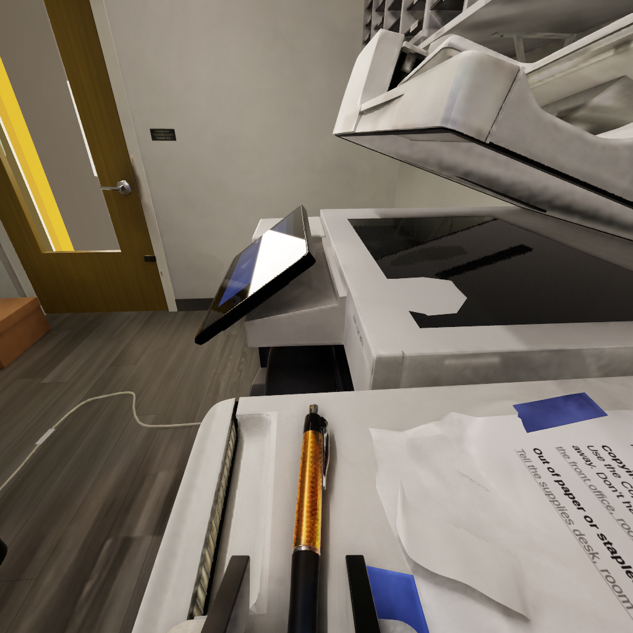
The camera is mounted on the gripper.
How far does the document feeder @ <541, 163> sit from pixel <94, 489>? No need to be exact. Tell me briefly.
approx 159 cm

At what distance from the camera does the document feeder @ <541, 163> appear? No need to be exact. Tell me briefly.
Estimated at 18 cm.

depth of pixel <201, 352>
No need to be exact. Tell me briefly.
Estimated at 197 cm.

